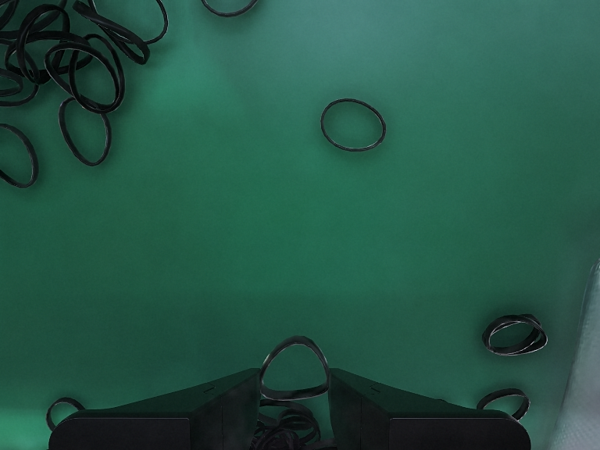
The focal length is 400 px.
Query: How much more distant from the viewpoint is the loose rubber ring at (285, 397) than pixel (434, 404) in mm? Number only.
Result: 60
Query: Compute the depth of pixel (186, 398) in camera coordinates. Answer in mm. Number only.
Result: 95
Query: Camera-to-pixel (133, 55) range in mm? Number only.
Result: 169
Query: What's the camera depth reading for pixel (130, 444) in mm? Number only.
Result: 81
